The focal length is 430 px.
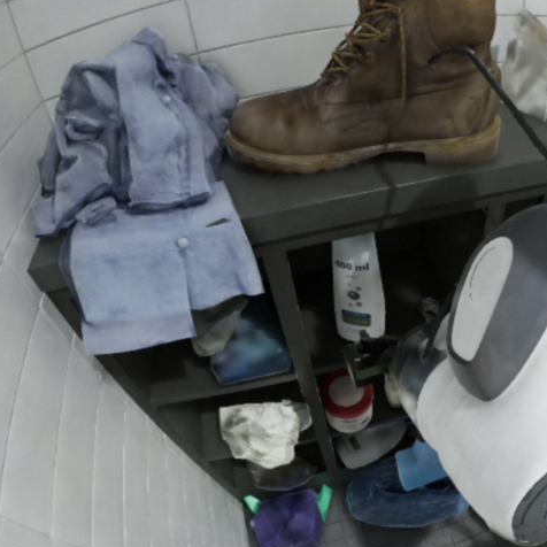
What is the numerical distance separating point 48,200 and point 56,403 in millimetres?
216

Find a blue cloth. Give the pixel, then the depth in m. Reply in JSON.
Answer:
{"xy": [158, 262], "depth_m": 0.398}

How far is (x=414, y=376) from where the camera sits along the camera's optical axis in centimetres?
28.4

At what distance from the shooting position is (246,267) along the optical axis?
413 millimetres

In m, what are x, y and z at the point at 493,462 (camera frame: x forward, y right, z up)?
(0.167, 0.100, -0.091)

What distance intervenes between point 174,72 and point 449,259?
450 mm

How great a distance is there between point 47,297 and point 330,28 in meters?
0.47

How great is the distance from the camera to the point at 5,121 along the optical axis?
394mm

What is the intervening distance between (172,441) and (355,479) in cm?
46.1

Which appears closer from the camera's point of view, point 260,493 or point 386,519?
point 386,519

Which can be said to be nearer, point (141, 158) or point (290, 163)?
point (141, 158)

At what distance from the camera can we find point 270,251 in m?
0.44

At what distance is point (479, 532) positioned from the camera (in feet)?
2.81

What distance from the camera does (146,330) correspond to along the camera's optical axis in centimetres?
41.7

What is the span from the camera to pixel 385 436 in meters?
0.92

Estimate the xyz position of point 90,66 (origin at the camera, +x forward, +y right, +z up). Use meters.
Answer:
(0.382, -0.198, 0.211)

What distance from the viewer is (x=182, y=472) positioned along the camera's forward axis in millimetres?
715

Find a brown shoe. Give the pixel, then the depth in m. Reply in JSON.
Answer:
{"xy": [325, 124], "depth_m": 0.395}

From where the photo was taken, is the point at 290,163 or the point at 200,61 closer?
the point at 290,163
